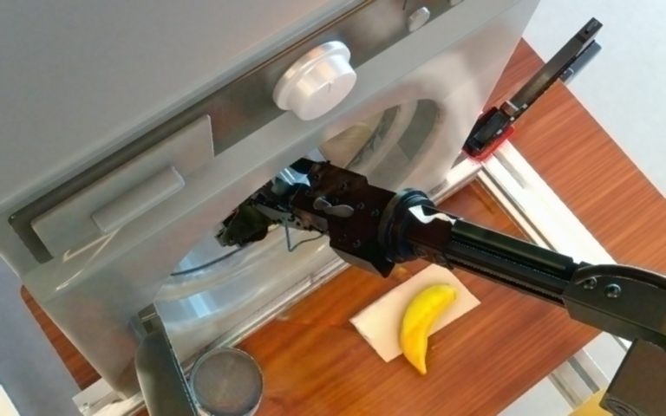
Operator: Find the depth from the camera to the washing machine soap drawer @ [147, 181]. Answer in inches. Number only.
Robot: 18.5
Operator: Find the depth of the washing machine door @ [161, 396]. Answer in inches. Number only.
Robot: 21.3
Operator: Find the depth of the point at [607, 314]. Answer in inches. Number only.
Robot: 19.1
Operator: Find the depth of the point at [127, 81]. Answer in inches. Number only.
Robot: 17.0
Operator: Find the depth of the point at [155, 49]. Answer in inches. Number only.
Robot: 17.3
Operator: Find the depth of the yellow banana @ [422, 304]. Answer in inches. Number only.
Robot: 34.5
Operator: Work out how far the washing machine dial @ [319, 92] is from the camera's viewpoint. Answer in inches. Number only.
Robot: 19.1
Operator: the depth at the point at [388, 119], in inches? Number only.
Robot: 29.7
